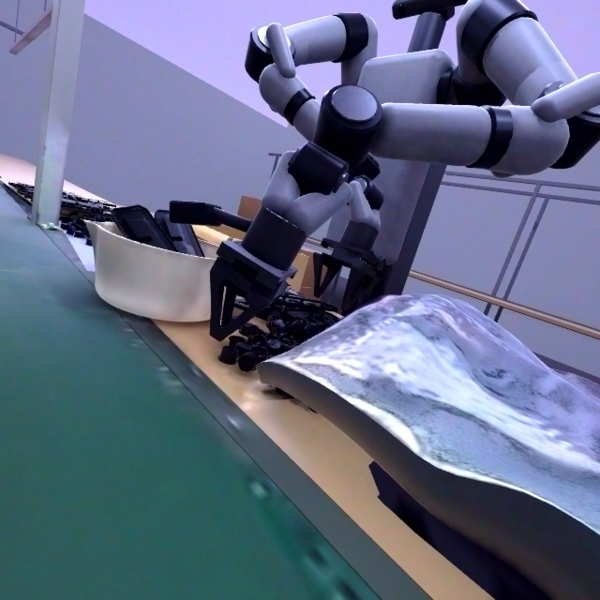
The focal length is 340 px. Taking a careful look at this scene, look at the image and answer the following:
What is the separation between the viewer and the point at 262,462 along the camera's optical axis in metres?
0.22

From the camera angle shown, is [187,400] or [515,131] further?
[515,131]

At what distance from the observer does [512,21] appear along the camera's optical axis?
0.49 metres

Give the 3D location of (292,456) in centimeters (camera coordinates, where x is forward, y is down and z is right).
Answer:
(23.7, 10.7, -0.5)

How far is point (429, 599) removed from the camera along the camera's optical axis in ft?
0.54

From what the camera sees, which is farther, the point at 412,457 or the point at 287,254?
the point at 287,254

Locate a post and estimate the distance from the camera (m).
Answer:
(49,160), 0.689 m

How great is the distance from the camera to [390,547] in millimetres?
187

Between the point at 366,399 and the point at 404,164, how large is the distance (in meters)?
0.61

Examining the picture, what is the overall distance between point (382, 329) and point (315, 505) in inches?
6.11

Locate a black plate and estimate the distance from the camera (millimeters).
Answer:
(300,300), 576 millimeters

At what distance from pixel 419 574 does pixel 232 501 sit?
0.10m

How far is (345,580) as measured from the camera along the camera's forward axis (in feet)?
0.53

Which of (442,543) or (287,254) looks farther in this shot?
(287,254)

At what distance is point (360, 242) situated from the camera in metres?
0.58

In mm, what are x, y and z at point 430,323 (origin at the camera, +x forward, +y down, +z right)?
(313, 22, 119)

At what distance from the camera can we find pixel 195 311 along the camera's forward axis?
0.41 metres

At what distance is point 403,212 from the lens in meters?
0.73

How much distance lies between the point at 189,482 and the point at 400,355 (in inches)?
6.79
